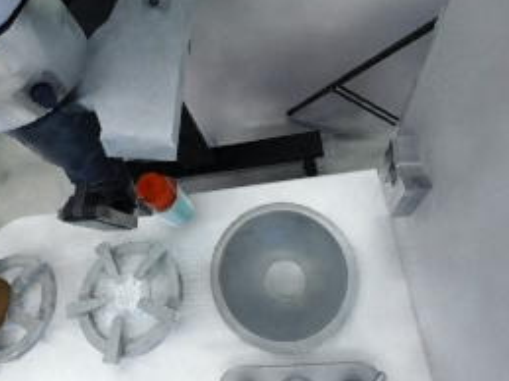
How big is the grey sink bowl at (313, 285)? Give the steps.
Physical size ~ 16.3 cm
Edge pixels: (284, 202), (284, 353)
Size in the image = 353 - 202 = 151 px
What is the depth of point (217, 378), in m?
0.358
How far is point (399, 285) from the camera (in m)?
0.354
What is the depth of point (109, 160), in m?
0.270
